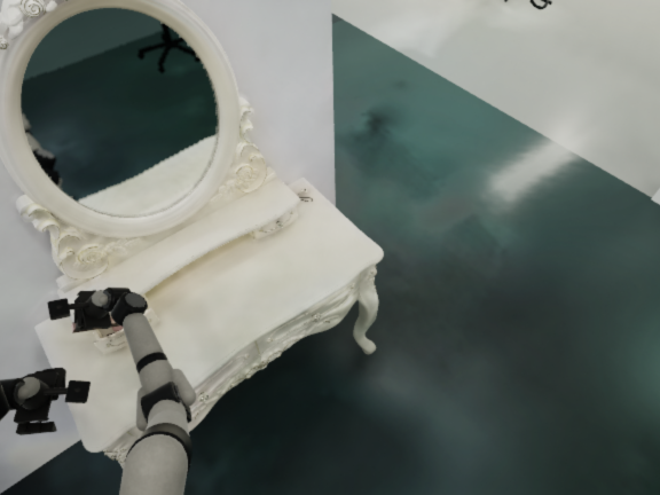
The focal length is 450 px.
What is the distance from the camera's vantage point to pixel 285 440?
1.843 metres

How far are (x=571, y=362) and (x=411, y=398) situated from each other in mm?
737

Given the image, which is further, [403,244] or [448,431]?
[403,244]

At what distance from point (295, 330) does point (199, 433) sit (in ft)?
2.545

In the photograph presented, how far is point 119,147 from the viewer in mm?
1128

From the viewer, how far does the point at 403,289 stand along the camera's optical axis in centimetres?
227.7

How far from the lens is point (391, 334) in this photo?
2.128 metres

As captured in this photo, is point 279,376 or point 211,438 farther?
point 279,376

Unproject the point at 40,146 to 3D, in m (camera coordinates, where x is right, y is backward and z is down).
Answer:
(-0.650, -1.003, -0.228)

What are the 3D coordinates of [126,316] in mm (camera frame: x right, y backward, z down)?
(-456, -1004, 155)

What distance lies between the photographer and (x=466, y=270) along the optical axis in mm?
2340

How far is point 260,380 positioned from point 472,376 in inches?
36.63

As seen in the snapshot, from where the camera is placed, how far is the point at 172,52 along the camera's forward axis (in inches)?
41.87

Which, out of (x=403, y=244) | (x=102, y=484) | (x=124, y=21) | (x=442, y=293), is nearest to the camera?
(x=124, y=21)

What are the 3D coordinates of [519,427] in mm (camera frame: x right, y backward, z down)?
(772, -1869, 736)

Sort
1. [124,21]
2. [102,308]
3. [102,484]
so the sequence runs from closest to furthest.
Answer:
[124,21]
[102,308]
[102,484]

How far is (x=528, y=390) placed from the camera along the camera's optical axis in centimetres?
196.3

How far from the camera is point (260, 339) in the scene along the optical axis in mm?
1357

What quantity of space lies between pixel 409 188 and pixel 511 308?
0.908 metres

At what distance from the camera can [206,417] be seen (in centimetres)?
190.0

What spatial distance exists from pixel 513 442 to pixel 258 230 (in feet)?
4.360

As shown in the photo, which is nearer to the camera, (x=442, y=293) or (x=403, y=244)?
(x=442, y=293)

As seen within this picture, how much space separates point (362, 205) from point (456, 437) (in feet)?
4.306
